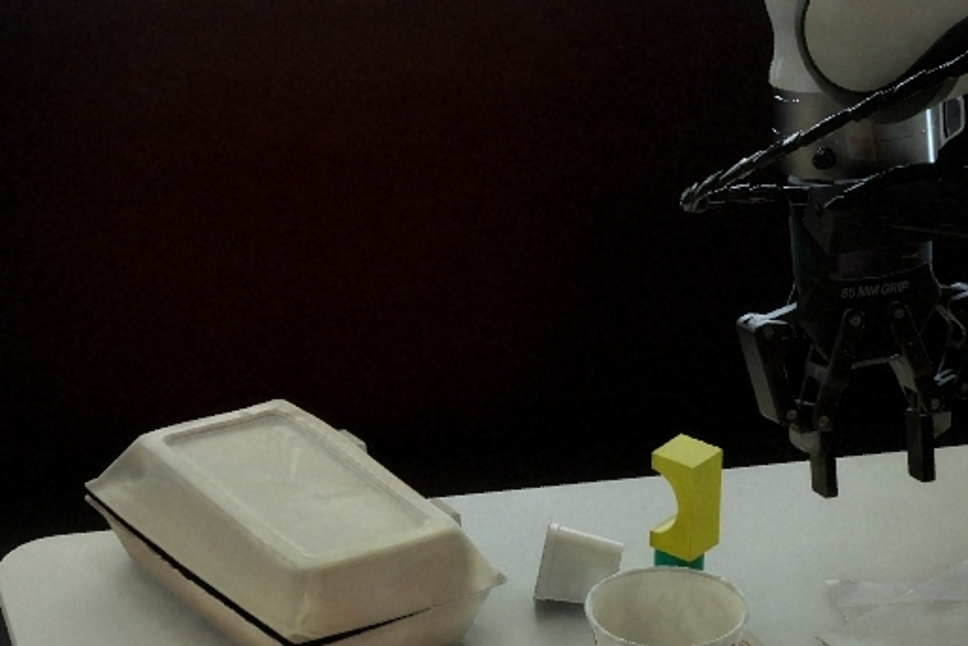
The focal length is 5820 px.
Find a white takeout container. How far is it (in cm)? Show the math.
Location: (191, 507)
Endpoints: (222, 631), (364, 442)
Apparent span = sqrt((364 - 222)^2 + (631 - 442)^2) = 236 px
True span ≈ 14.2 cm
Distance = focal length * true span / apparent span = 5820 * 14.2 / 236 = 350.2 cm
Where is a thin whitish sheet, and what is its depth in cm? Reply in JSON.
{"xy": [846, 592], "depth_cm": 335.6}
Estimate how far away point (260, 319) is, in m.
3.960
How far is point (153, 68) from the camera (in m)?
3.878
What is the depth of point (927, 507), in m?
3.452
